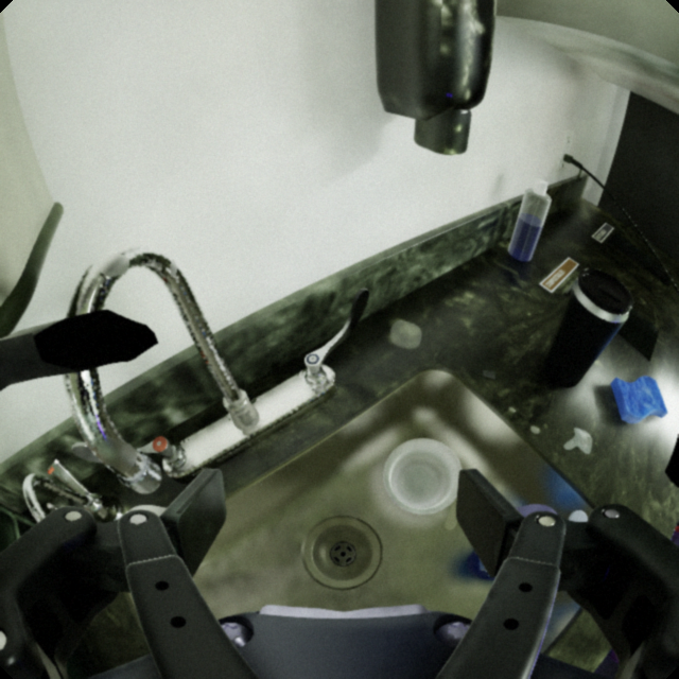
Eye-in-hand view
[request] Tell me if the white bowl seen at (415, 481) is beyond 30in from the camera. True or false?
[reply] false
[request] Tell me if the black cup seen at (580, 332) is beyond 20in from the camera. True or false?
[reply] false
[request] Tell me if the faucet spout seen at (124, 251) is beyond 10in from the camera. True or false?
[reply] false
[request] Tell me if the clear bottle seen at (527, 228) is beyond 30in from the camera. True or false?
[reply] false
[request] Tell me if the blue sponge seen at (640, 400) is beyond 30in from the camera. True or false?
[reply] false
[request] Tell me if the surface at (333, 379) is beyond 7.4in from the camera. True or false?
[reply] true
